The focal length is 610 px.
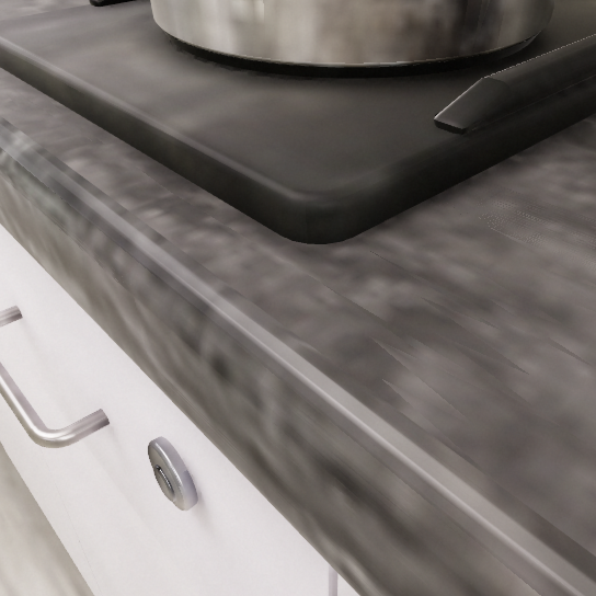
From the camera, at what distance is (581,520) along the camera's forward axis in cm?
8.4

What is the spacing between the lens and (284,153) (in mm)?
152

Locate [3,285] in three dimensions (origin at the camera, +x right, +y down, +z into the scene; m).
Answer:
(-0.163, -0.007, 0.345)

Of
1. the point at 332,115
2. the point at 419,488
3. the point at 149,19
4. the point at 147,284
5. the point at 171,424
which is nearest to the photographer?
the point at 419,488

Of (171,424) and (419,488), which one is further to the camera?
(171,424)

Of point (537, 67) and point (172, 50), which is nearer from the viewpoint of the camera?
point (537, 67)

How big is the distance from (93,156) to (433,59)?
108 millimetres

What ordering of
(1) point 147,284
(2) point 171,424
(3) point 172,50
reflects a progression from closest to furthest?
(1) point 147,284 → (2) point 171,424 → (3) point 172,50

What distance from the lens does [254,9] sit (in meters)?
0.19

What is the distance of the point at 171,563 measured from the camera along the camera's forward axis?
12.54 inches

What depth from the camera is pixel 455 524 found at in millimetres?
87

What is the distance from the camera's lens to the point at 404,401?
10.2cm

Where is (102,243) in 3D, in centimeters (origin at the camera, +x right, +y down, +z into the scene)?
(-4.8, -1.3, 15.2)

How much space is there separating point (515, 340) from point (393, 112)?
8.6cm

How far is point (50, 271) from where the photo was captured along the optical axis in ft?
0.65

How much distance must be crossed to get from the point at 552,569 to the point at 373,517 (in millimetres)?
28

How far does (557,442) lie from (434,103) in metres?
0.11

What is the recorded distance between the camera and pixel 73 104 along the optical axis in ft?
0.68

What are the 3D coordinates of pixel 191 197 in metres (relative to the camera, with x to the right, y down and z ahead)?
(-0.028, -0.026, 0.160)

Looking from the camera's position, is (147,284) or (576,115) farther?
(576,115)

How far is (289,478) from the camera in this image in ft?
0.39

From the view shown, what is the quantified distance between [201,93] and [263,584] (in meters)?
0.15

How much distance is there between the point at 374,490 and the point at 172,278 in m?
0.06
